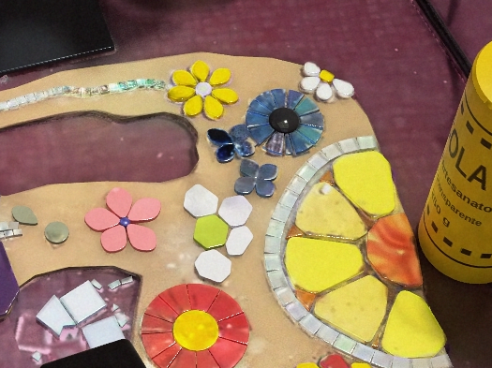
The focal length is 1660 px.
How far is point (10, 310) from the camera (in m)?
0.920
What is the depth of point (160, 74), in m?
1.011
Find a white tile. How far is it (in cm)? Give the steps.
Pixel: (53, 316)
Opposite edges: (44, 325), (65, 310)
Apparent size = √((65 − 44)² + (325 − 310)²) = 26 px
Physical size ≈ 1.5 cm
Depth = focal length × physical size / apparent size = 1660 × 1.5 / 26 = 95.8 cm
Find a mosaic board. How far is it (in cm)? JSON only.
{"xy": [291, 348], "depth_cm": 92.1}
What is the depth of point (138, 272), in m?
0.938
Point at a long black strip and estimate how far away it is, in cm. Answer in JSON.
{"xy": [457, 56], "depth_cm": 103.1}
